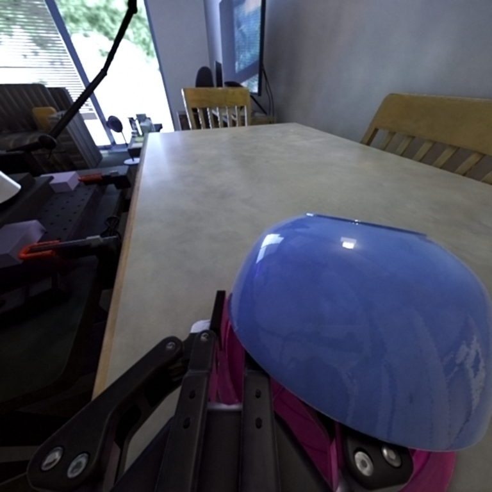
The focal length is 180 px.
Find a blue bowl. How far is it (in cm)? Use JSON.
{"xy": [334, 284], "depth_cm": 7.2}
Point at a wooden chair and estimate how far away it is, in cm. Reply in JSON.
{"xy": [476, 135], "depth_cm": 44.6}
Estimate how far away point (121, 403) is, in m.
0.076
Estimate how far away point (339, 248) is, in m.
0.078
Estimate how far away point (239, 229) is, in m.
0.285
